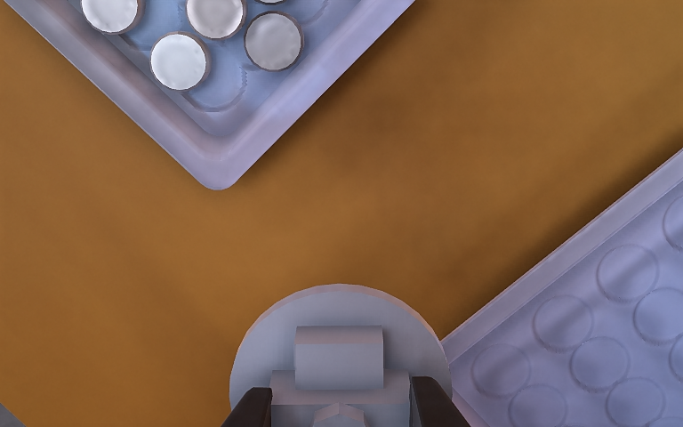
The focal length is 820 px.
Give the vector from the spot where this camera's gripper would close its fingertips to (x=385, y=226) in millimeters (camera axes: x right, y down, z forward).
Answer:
(10, -25, 69)

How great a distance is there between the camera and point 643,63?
0.17 meters

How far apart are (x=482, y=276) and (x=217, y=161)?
67 mm

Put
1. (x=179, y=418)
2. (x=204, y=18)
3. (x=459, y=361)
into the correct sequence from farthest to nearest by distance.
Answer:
(x=179, y=418)
(x=459, y=361)
(x=204, y=18)

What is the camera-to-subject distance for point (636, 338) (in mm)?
172

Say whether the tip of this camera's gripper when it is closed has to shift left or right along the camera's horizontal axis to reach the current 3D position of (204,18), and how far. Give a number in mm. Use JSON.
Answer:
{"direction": "left", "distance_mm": 25}

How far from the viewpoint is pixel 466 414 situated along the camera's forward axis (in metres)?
0.17

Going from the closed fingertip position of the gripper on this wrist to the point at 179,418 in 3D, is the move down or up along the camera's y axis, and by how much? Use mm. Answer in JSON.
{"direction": "down", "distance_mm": 21}

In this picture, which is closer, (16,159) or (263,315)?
(263,315)

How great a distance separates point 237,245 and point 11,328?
0.06 metres

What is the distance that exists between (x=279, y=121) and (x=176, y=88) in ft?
0.07

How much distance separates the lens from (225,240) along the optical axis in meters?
0.18

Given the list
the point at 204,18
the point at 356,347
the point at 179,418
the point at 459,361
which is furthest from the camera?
the point at 179,418

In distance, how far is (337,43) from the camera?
0.15 meters

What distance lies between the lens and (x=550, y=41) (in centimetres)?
17.0

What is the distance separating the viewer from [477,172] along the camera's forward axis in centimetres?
17.8

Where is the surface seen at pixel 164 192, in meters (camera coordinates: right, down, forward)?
(-0.039, -0.005, 0.181)

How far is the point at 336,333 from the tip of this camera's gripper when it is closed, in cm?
1.1

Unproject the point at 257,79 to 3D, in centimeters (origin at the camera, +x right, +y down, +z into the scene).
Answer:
(-1.6, -2.6, 15.7)

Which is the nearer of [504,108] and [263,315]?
[263,315]

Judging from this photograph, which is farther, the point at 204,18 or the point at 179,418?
the point at 179,418

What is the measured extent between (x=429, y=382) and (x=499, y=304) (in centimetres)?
6.4

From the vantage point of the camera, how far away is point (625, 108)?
0.17 m

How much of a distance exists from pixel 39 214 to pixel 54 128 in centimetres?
2.0

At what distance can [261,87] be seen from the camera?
15.7cm

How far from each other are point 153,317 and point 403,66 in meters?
0.08

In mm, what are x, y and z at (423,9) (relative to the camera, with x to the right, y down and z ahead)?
(17, -42, 169)
